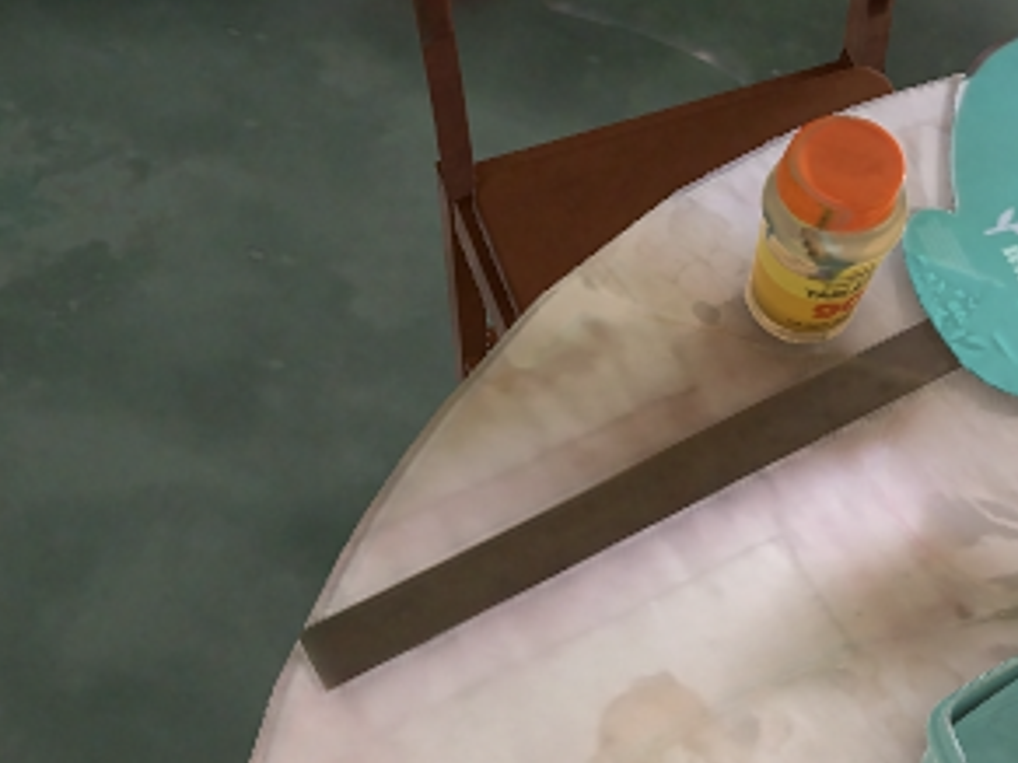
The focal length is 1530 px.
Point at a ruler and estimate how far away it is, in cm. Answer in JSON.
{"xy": [624, 516], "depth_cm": 63.5}
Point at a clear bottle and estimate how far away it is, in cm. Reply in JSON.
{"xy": [788, 274], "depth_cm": 63.0}
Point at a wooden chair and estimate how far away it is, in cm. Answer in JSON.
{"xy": [509, 197], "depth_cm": 114.3}
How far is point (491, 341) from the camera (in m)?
1.41
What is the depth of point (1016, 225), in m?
0.72
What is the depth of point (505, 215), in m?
1.14
